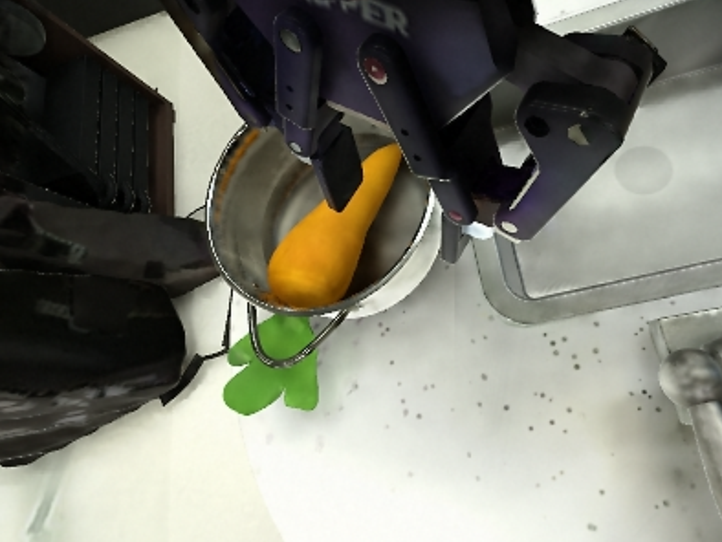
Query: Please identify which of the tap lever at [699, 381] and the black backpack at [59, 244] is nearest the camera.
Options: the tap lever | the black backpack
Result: the tap lever
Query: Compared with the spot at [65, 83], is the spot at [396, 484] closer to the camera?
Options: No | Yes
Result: Yes
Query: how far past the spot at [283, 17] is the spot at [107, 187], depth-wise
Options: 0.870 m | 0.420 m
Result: 0.870 m
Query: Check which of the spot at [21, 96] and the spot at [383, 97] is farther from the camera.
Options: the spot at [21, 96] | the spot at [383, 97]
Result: the spot at [21, 96]
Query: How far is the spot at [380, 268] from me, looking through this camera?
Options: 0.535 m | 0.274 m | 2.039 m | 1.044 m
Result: 0.274 m
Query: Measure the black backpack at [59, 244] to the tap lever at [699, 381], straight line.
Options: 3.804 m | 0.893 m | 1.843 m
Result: 0.893 m
